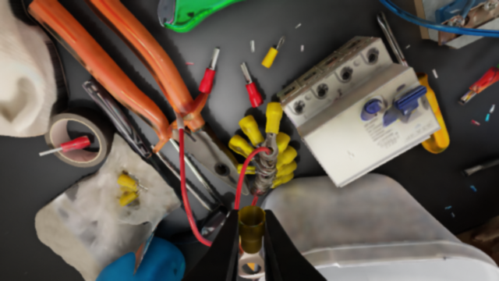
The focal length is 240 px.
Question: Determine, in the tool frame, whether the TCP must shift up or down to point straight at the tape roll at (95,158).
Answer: down

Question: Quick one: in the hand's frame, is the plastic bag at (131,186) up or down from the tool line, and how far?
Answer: down by 6.1 cm

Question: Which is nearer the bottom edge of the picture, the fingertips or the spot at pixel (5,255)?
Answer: the spot at pixel (5,255)

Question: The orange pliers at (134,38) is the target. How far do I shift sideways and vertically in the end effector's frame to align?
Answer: left by 8.4 cm, then up by 6.7 cm

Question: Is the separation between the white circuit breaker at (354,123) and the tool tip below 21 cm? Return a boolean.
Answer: true

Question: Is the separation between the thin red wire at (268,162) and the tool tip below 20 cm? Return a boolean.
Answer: true

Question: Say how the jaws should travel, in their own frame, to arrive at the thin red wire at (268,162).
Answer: right by 1.6 cm, then down by 2.9 cm, then forward by 9.2 cm

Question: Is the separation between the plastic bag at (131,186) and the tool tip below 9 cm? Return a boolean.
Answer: false

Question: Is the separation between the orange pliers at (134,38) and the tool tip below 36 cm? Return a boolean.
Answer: true

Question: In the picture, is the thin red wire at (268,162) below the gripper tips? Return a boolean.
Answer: false

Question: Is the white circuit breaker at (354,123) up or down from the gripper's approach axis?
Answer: up

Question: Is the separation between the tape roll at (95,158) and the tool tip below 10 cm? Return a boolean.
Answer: false

